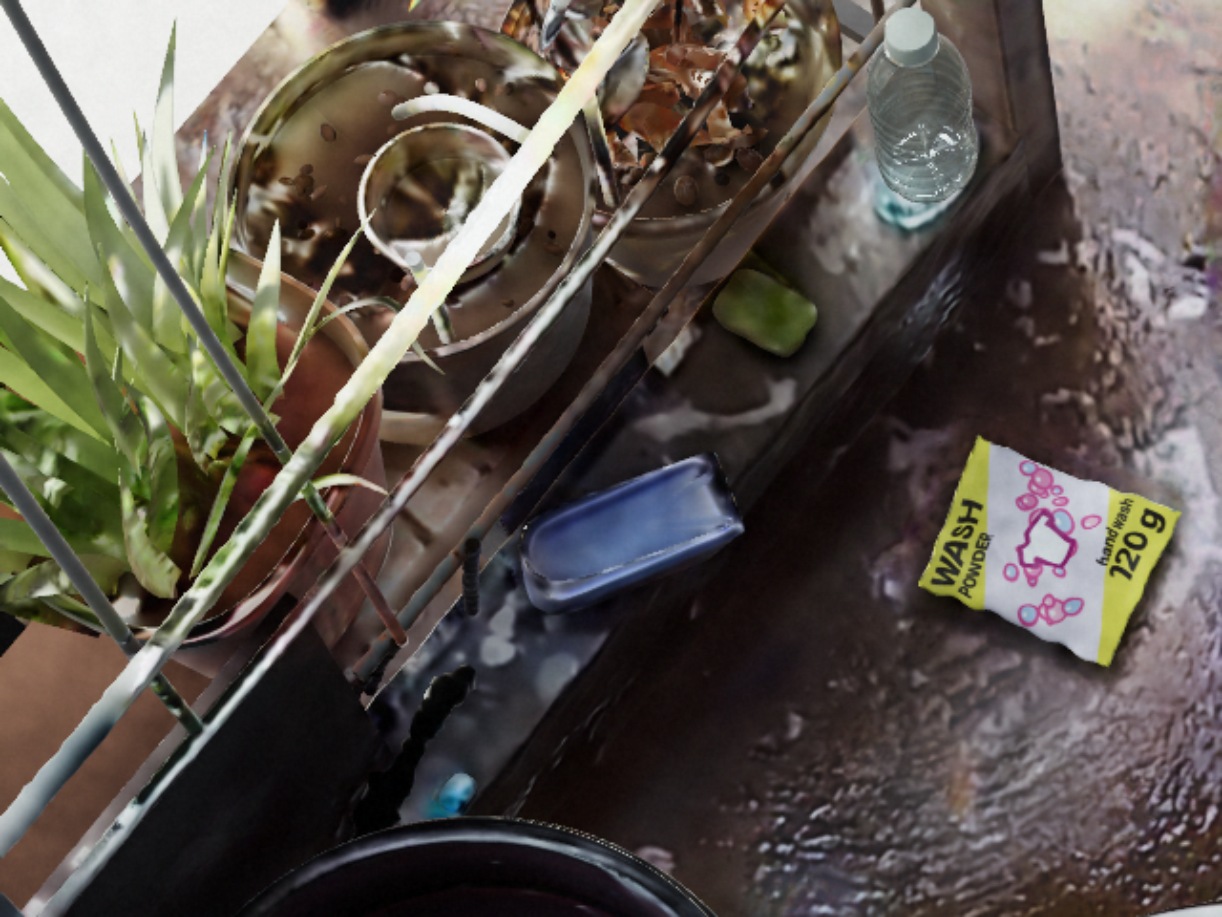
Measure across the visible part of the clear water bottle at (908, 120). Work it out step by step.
True span ~ 5.8 cm
Endpoints: (872, 125), (971, 114)
Span in the image = sqrt((971 - 872)**2 + (125 - 114)**2) = 100 px
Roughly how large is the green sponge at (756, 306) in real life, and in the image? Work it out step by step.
True span ~ 5.8 cm
Endpoints: (723, 289), (807, 333)
Span in the image = sqrt((807 - 723)**2 + (333 - 289)**2) = 95 px
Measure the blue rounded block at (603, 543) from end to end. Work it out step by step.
True span ~ 13.0 cm
Endpoints: (523, 575), (733, 493)
Span in the image = sqrt((733 - 523)**2 + (575 - 493)**2) = 225 px
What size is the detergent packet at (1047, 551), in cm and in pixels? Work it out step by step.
True span ~ 12.7 cm
Endpoints: (949, 512), (1143, 590)
Span in the image = sqrt((1143 - 949)**2 + (590 - 512)**2) = 209 px
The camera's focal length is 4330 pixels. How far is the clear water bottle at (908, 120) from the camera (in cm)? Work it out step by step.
Depth = focal length * true span / span in the image = 4330 * 5.8 / 100 = 251.1 cm
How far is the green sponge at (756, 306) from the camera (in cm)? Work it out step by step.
Depth = focal length * true span / span in the image = 4330 * 5.8 / 95 = 264.4 cm
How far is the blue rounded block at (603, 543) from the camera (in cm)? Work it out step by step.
Depth = focal length * true span / span in the image = 4330 * 13.0 / 225 = 250.2 cm
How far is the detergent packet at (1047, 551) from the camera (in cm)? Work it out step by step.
Depth = focal length * true span / span in the image = 4330 * 12.7 / 209 = 263.1 cm
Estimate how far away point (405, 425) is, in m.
2.418
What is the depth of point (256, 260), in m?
2.302
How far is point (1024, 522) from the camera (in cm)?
259.2
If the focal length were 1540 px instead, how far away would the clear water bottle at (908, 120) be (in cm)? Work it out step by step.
Depth = focal length * true span / span in the image = 1540 * 5.8 / 100 = 89.3 cm
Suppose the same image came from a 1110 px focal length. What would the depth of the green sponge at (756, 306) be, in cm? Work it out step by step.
Depth = focal length * true span / span in the image = 1110 * 5.8 / 95 = 67.8 cm
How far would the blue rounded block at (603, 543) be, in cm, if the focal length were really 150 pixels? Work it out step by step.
Depth = focal length * true span / span in the image = 150 * 13.0 / 225 = 8.7 cm
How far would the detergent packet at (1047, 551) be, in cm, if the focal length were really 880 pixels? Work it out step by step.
Depth = focal length * true span / span in the image = 880 * 12.7 / 209 = 53.5 cm
